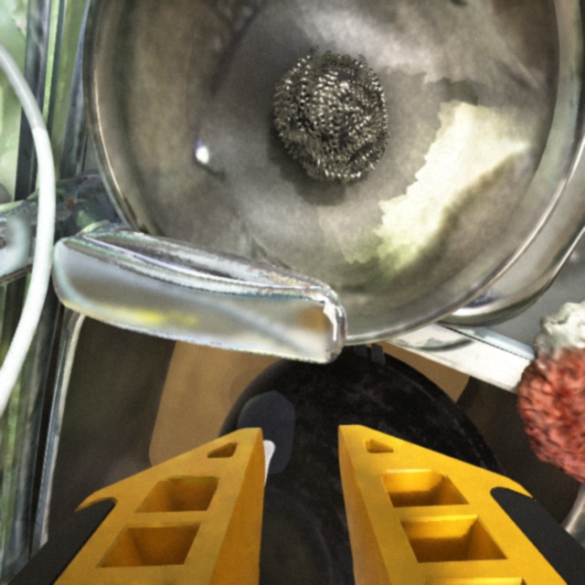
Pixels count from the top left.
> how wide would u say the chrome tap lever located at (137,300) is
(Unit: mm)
36
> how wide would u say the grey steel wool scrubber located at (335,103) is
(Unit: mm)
50
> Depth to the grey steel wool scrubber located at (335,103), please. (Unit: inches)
6.7
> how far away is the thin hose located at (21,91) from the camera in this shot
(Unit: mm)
166
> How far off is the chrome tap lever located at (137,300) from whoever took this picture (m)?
0.148
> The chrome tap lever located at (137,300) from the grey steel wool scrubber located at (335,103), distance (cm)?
11.4
